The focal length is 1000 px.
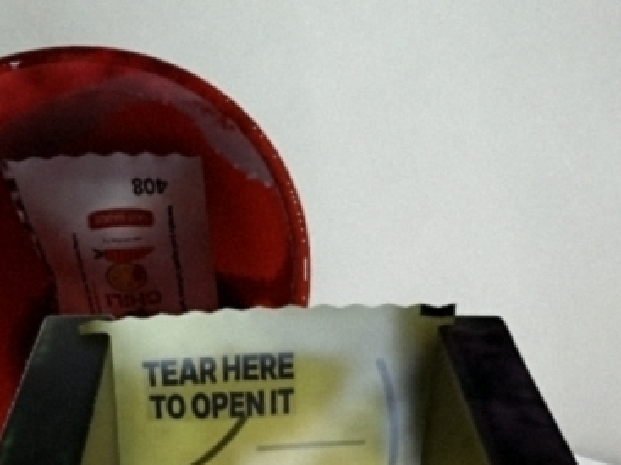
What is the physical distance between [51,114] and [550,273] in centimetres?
15.6

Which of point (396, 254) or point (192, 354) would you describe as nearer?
point (192, 354)

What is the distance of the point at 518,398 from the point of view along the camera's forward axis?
0.295 feet

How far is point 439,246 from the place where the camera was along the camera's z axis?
0.969ft

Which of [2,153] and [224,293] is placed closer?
[2,153]

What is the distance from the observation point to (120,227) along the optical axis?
219 millimetres

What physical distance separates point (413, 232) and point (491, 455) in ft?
0.706

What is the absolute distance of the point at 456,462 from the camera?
93 mm

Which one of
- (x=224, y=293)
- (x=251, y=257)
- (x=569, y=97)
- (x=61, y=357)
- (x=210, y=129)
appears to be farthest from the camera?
(x=569, y=97)

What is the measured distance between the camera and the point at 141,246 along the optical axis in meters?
0.222

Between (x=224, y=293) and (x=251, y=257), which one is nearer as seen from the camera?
(x=251, y=257)

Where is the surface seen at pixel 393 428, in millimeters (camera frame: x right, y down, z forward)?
(9, 21, 107)

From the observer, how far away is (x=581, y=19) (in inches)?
12.52

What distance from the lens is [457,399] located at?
9.3 centimetres

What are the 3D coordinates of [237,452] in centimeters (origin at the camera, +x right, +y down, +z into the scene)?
(-0.8, 2.3, 10.4)

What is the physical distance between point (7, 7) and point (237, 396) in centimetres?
24.4

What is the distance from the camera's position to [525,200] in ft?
0.986

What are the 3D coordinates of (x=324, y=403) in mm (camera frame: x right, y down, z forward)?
(1, 18, 104)

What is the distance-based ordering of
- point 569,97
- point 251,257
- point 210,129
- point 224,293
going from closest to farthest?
point 210,129 → point 251,257 → point 224,293 → point 569,97

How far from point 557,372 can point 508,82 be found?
89 mm

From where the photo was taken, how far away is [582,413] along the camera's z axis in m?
0.283

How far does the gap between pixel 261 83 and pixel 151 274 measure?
99mm

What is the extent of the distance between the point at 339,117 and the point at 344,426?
0.680ft
